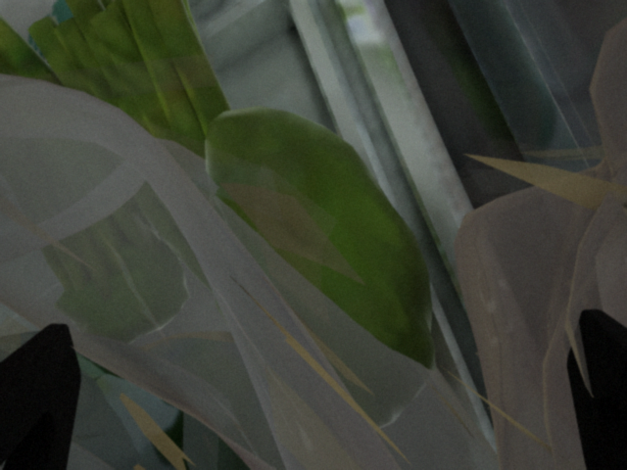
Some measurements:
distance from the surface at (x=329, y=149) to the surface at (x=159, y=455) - 134 mm.
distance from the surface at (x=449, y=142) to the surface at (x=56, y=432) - 285 mm.
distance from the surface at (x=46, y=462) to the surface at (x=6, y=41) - 325 mm.
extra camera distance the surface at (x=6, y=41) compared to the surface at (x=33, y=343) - 269 mm.
